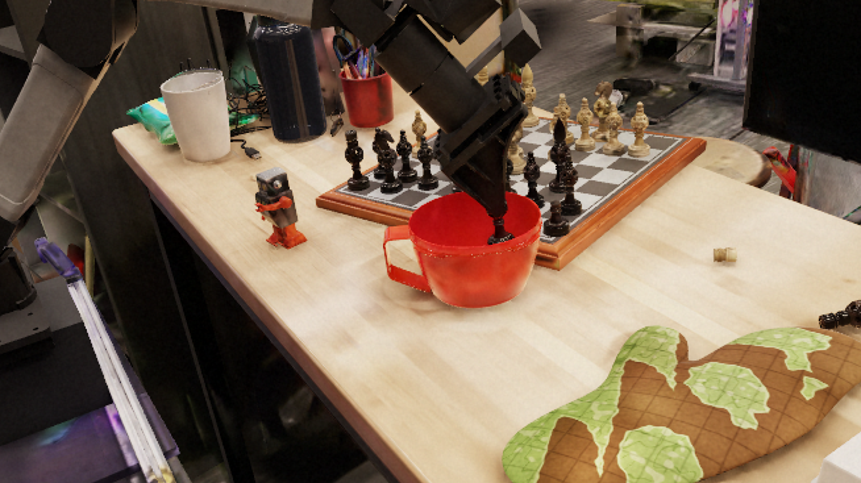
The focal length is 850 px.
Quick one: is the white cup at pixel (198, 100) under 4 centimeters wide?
No.
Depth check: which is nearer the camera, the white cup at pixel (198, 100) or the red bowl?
Looks like the red bowl.
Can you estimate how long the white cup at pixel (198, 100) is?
Around 15.3 centimeters long.
